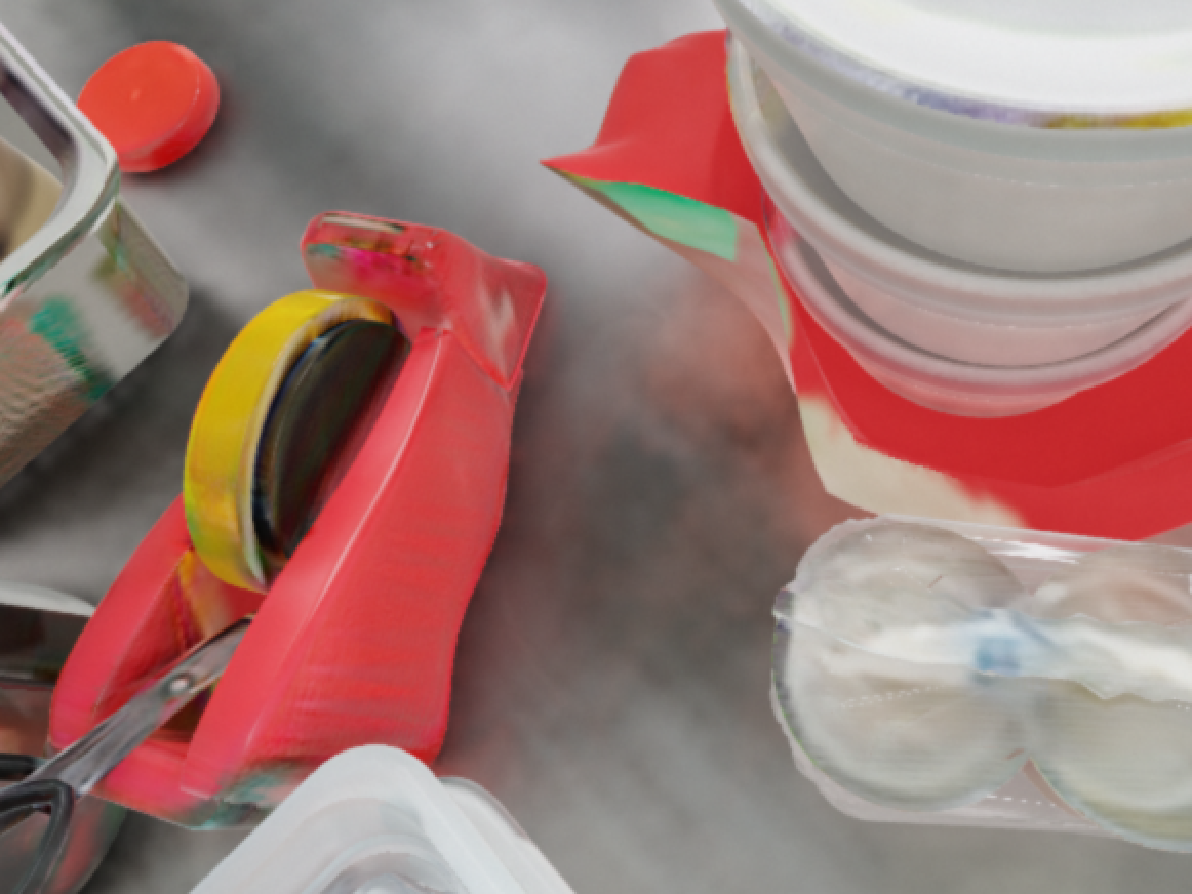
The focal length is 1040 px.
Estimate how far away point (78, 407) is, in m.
0.423
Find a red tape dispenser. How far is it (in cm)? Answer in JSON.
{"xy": [401, 357], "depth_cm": 34.1}
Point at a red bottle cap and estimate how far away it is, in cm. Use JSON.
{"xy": [181, 101], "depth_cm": 47.0}
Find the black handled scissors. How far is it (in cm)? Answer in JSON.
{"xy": [31, 774], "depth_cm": 26.6}
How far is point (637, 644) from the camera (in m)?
0.355
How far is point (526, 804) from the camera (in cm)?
34.1
